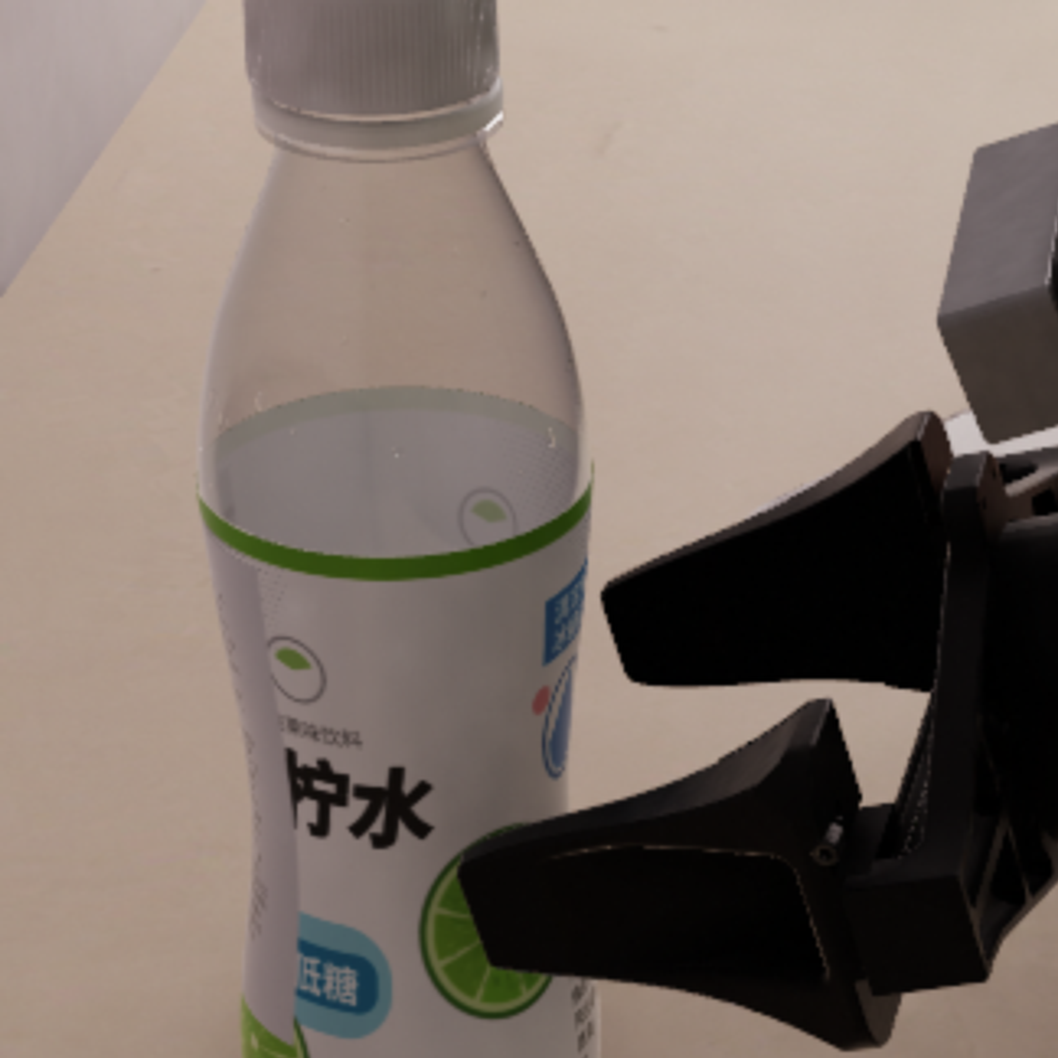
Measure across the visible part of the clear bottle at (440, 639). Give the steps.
True span ≈ 6.1 cm
Endpoints: (225, 648), (580, 634)
Apparent span = √((580 - 225)² + (648 - 634)²) = 355 px
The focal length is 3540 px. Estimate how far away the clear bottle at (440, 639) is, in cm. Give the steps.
Distance from the camera = focal length · true span / apparent span = 3540 · 6.1 / 355 = 60.8 cm
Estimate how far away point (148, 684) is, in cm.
82.6
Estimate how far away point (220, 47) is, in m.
1.209
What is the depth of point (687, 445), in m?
0.945
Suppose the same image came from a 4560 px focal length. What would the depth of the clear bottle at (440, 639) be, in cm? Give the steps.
Distance from the camera = focal length · true span / apparent span = 4560 · 6.1 / 355 = 78.4 cm
